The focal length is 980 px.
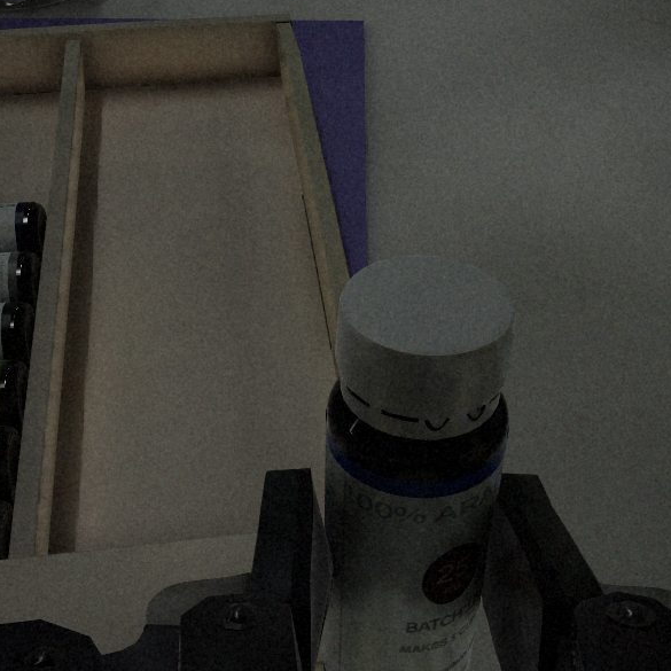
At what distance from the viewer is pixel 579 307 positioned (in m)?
0.330

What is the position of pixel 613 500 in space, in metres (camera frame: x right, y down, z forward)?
(0.078, 0.046, 0.276)

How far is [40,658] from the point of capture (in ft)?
0.299

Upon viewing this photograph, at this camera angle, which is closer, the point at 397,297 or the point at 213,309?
the point at 397,297

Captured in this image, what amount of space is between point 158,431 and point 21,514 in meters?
0.057

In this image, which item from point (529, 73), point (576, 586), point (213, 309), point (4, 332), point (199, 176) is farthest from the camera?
point (529, 73)

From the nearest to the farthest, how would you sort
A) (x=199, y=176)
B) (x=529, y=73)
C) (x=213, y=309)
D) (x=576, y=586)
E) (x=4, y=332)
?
(x=576, y=586) < (x=4, y=332) < (x=213, y=309) < (x=199, y=176) < (x=529, y=73)

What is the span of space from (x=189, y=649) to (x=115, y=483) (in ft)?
0.618

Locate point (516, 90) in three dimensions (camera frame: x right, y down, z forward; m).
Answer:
(0.078, -0.105, 0.424)

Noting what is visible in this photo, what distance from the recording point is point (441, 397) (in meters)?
0.114

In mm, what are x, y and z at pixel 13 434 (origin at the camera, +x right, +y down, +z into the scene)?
(-86, 26, 262)

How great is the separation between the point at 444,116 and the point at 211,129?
0.316ft

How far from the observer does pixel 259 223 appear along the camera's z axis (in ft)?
1.165

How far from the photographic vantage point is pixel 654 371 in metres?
0.310

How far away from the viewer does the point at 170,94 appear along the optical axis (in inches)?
16.21

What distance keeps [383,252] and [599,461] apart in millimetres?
109

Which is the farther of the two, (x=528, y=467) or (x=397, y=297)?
(x=528, y=467)

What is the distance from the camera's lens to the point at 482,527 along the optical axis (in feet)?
0.432

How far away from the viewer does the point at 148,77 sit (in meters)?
0.413

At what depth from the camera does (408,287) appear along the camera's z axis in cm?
12.1

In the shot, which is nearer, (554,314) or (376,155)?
(554,314)

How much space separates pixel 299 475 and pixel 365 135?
280mm

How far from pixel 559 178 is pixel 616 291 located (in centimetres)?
6.4
